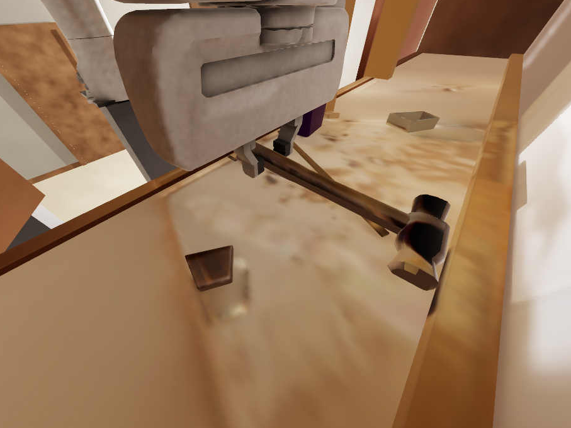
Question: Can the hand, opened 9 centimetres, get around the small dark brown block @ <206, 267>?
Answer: Yes

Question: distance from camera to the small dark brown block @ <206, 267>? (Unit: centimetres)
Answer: Approximately 18.1 centimetres

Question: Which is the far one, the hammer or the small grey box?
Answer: The small grey box

